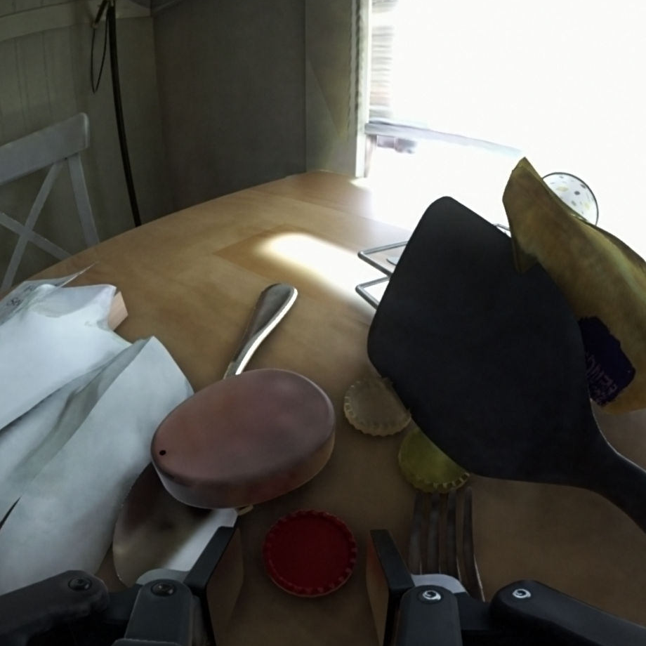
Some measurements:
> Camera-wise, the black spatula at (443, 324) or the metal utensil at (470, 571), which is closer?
the metal utensil
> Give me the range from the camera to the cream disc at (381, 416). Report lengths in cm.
15.3 centimetres
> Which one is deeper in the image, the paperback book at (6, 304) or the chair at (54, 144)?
the chair
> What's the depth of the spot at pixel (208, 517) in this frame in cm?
11.5 centimetres
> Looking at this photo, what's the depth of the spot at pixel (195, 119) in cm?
79.8 centimetres
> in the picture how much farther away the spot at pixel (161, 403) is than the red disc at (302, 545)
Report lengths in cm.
4.4 centimetres
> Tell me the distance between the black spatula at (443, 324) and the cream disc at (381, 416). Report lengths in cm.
4.9 centimetres
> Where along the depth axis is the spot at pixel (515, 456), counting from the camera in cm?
9.9 centimetres
